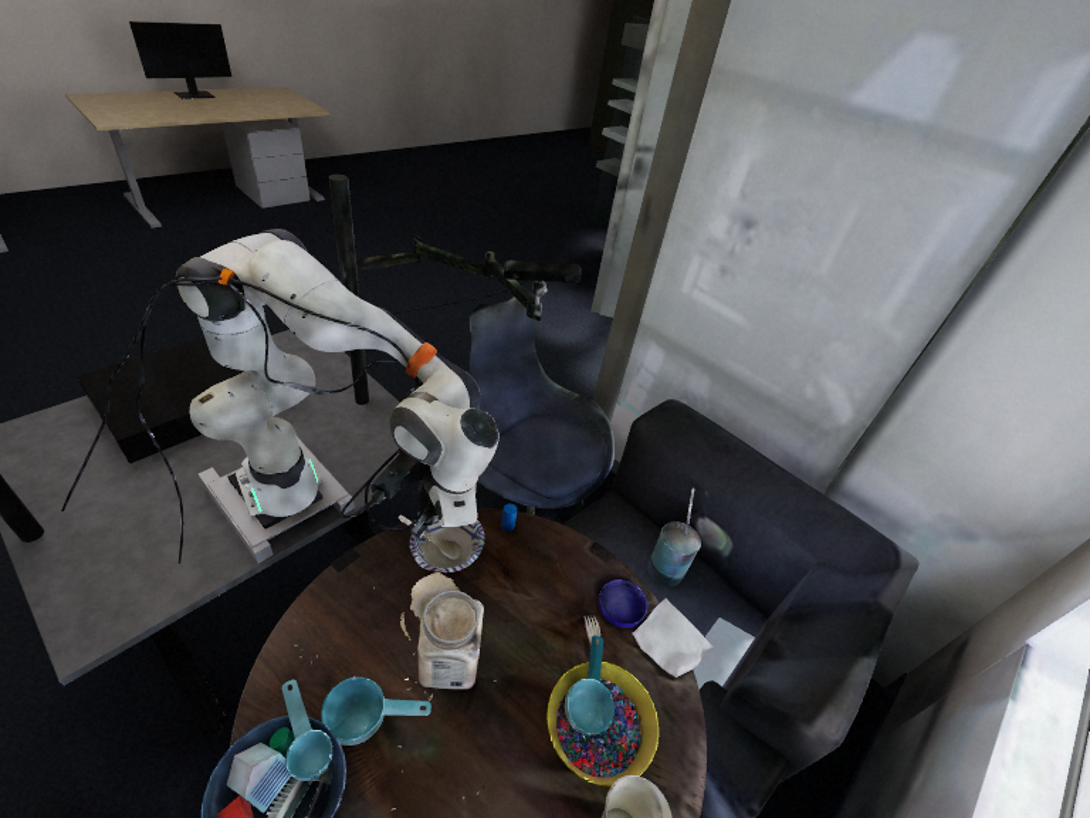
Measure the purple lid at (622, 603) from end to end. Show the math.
Physical span ≈ 9.7 cm
Edges: (598, 603), (646, 603)
Apparent span = 646 - 598 = 48 px
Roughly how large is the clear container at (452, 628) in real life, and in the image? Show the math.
Physical span ≈ 16.6 cm
Edges: (444, 688), (454, 590)
Apparent span = sqrt((454 - 444)^2 + (688 - 590)^2) = 99 px
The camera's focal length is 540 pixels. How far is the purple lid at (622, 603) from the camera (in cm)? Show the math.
Depth = focal length * physical span / apparent span = 540 * 9.7 / 48 = 109.1 cm
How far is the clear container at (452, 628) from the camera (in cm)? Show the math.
Depth = focal length * physical span / apparent span = 540 * 16.6 / 99 = 90.5 cm
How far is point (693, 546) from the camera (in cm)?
185.5
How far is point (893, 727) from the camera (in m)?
1.771
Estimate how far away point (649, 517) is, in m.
2.141
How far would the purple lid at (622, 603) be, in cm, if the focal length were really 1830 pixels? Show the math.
Depth = focal length * physical span / apparent span = 1830 * 9.7 / 48 = 369.8 cm
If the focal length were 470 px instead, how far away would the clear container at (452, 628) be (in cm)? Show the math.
Depth = focal length * physical span / apparent span = 470 * 16.6 / 99 = 78.8 cm
